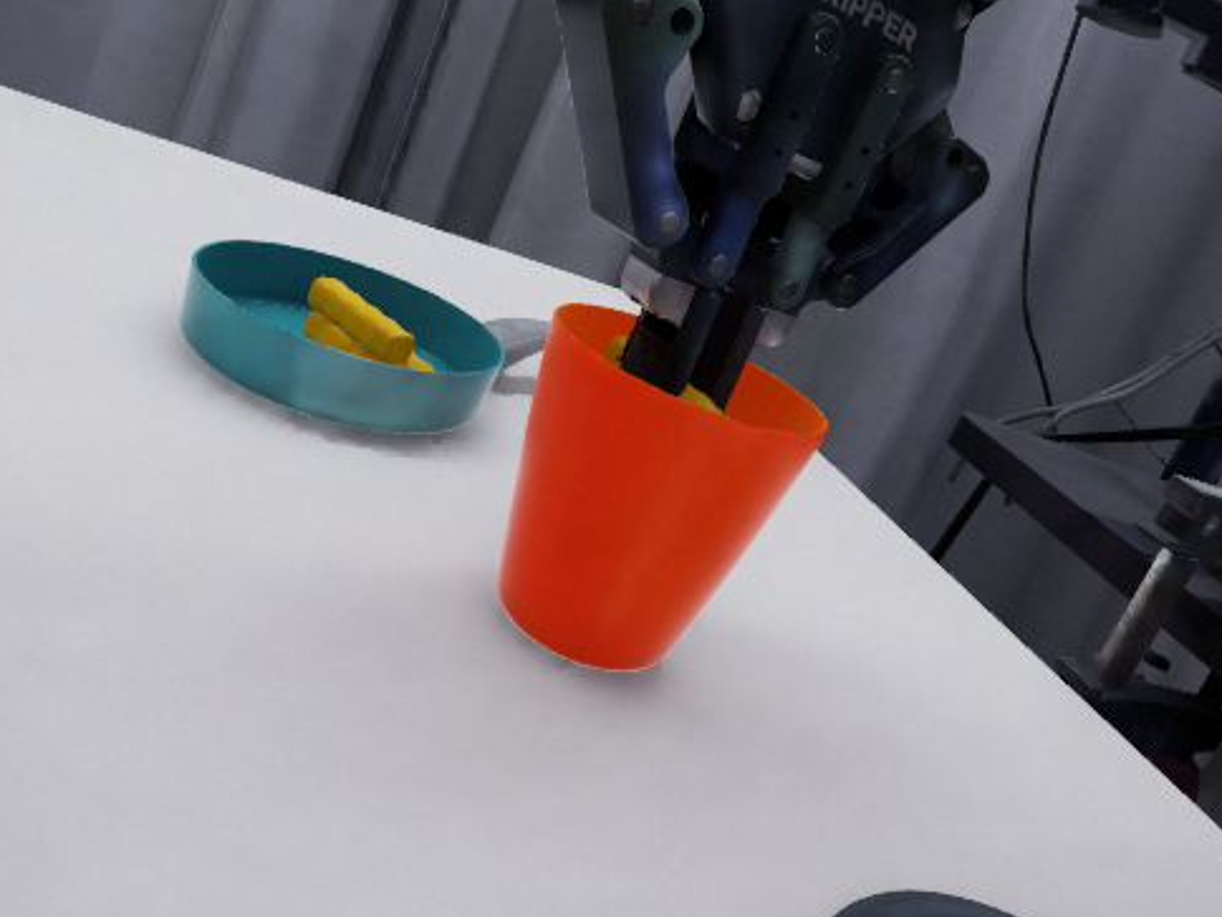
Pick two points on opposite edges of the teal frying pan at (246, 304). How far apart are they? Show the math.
True size: about 10.5 cm
Edge pixels: (184, 294), (491, 386)
Size in pixels = sqrt((491 - 184)^2 + (386 - 294)^2) = 320 px
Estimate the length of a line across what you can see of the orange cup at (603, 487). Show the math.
True size: about 6.3 cm
Edge pixels: (520, 452), (746, 548)
Size in pixels = sqrt((746 - 520)^2 + (548 - 452)^2) = 246 px
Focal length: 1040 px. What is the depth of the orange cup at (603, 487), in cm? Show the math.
Distance = focal length * true size / size in pixels = 1040 * 6.3 / 246 = 26.6 cm
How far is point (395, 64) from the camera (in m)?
1.16
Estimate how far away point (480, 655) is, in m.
0.26
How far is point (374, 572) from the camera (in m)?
0.27
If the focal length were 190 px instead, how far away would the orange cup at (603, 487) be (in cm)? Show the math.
Distance = focal length * true size / size in pixels = 190 * 6.3 / 246 = 4.9 cm
